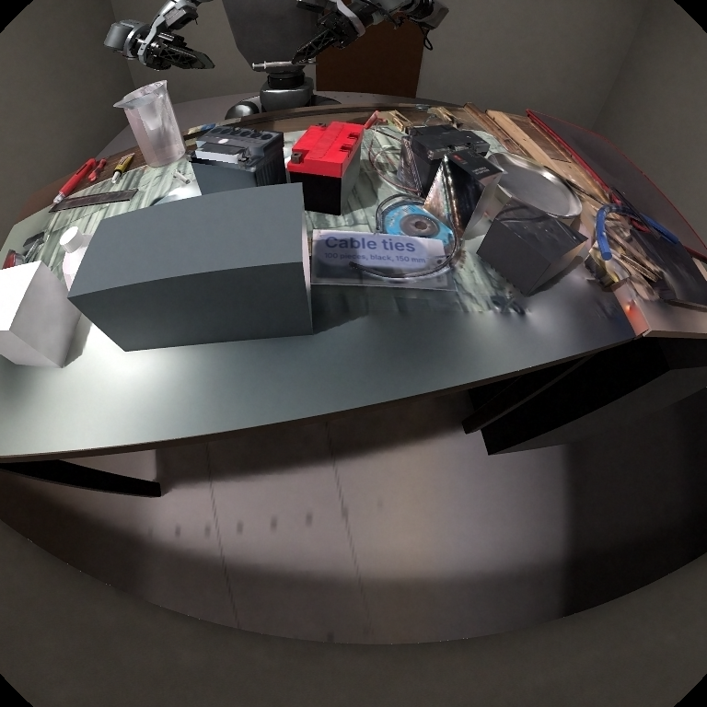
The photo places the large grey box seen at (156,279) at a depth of 8.5 inches.
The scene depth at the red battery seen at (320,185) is 14.2 inches.
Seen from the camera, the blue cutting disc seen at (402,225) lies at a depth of 15.5 inches.
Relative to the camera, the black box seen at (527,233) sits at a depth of 12.7 inches.
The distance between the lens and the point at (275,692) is 16.2 inches.
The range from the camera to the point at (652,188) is 20.2 inches.
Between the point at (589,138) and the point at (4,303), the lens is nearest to the point at (4,303).
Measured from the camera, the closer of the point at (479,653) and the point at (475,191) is the point at (475,191).
